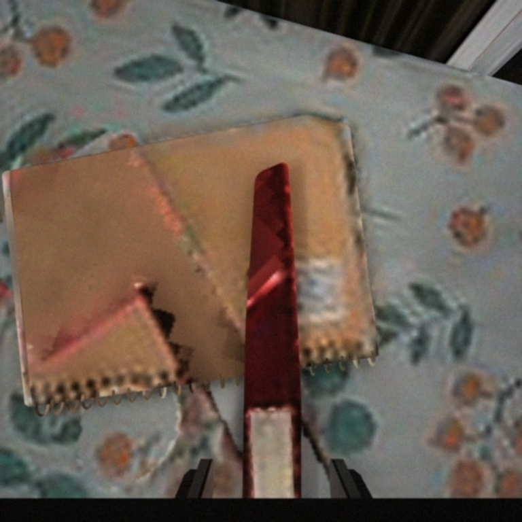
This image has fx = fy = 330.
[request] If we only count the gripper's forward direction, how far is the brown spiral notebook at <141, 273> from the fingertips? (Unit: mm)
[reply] 10 millimeters ahead.
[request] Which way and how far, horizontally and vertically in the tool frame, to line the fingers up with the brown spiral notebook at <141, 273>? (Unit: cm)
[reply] The gripper should go 7.8 centimeters to the left and 11.2 centimeters up.
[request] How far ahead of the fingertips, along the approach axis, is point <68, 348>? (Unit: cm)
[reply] Point <68, 348>: 1.0 centimeters.
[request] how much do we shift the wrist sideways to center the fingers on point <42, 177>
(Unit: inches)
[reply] For point <42, 177>: 5.6 inches to the left.
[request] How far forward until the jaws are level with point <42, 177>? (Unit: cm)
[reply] Still 1.2 centimeters.
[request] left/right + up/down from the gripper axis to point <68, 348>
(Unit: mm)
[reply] Aligning the claw with point <68, 348> in the gripper's own frame takes 120 millimeters to the left and 68 millimeters up.
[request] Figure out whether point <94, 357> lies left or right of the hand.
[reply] Looks like left.
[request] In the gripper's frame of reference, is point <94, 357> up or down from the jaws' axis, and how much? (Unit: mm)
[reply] The up/down offset of point <94, 357> from the tool axis, in the gripper's frame, is 63 millimeters up.
